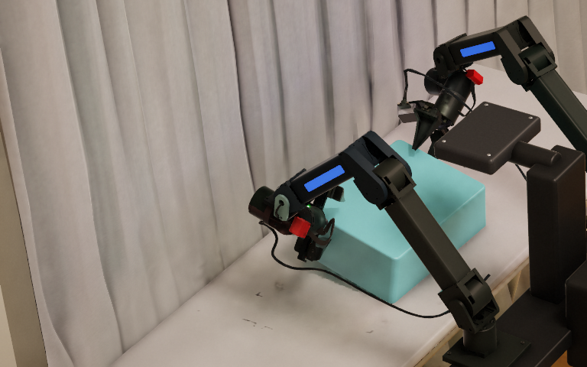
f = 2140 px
Guess how far the surface at column 396, row 23 is from the lens. In m, please.

4.71

Determine whether the surface at column 78, row 147 is positioned at a distance of less than 6.8 metres from the camera. Yes or no?

Yes.

How far is the surface at column 181, row 9 from me, looking through this camera, in m?

4.05

quick q: the surface at column 299, row 8 under 2 metres from the cam? Yes or no?

No.

